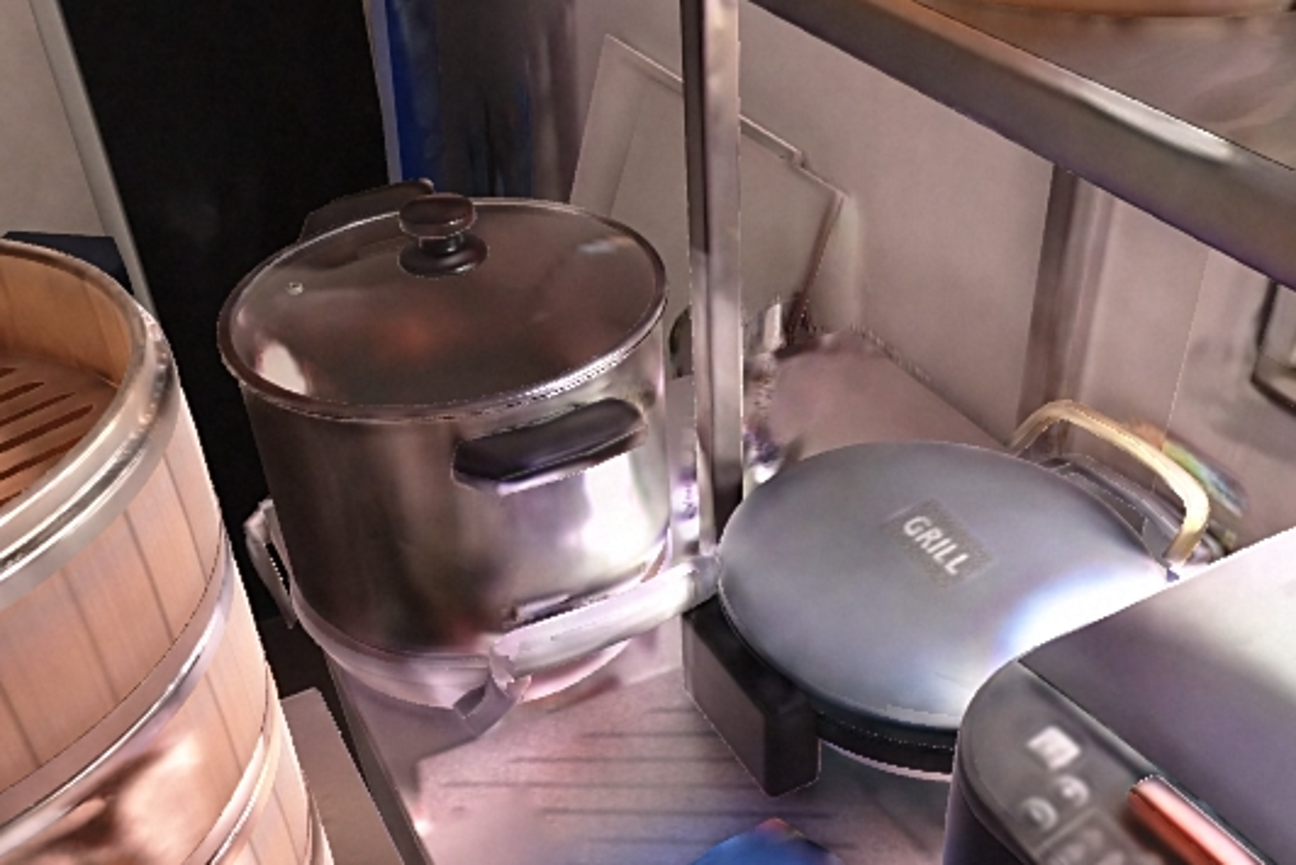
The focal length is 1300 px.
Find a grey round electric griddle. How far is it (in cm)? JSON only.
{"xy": [953, 547], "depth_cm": 79.9}
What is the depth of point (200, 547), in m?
0.350
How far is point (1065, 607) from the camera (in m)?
0.763
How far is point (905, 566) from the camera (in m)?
0.786
